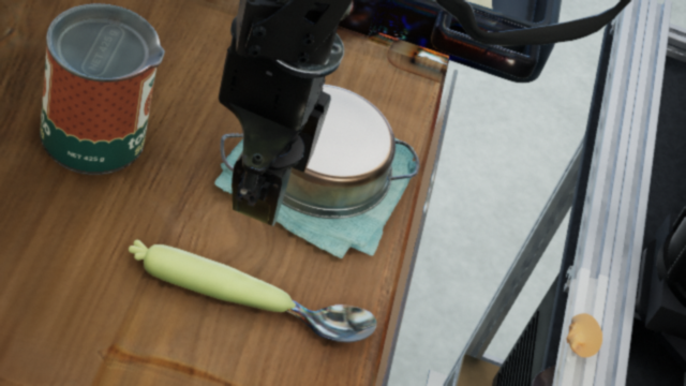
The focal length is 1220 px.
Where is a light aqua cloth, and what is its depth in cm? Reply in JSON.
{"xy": [336, 236], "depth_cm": 76.7}
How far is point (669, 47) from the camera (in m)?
1.045
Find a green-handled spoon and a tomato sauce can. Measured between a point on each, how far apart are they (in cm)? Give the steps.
Green-handled spoon: pixel (207, 270), depth ≈ 71.3 cm
Tomato sauce can: pixel (102, 117), depth ≈ 72.3 cm
Gap in the image plane ≈ 11.1 cm
Depth gap = 72.3 − 71.3 = 1.0 cm
Straight-line distance = √(gap in the image plane² + depth gap²) = √(11.1² + 1.0²) = 11.1 cm
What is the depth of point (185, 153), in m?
0.791
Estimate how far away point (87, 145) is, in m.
0.739
